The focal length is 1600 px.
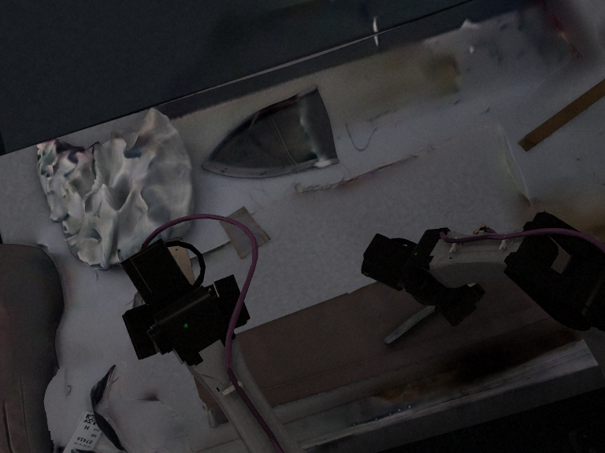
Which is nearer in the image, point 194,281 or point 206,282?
point 194,281

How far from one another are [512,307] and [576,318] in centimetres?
42.2

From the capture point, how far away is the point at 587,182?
7.981 feet

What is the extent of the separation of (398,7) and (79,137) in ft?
1.845

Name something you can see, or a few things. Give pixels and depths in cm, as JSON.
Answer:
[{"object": "grey iron soleplate", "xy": [287, 133], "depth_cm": 252.9}, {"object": "crumpled white cloth", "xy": [134, 187], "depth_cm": 245.1}, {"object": "white printed paper tag", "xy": [90, 435], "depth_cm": 233.1}, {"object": "wooden ruler strip", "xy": [573, 111], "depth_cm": 249.0}, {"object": "dark fabric strip", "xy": [112, 438], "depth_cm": 232.4}]

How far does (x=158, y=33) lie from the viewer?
2.654 m

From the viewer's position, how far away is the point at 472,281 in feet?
6.764

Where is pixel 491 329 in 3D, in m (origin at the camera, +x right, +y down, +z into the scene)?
(0.277, 0.150, 2.335)

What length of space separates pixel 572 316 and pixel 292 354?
0.551 metres

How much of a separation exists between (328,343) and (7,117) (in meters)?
0.676

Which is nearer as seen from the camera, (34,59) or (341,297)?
(341,297)

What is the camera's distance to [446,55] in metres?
2.565

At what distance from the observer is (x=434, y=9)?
8.583 ft

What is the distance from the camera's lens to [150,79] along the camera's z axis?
2.614 m

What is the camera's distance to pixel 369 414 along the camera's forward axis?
230.0 centimetres

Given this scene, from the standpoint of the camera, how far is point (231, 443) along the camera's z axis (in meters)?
2.303

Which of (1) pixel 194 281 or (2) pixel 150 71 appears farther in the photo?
(2) pixel 150 71

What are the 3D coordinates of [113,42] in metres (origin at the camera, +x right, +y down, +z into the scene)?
(-0.315, -0.307, 2.656)
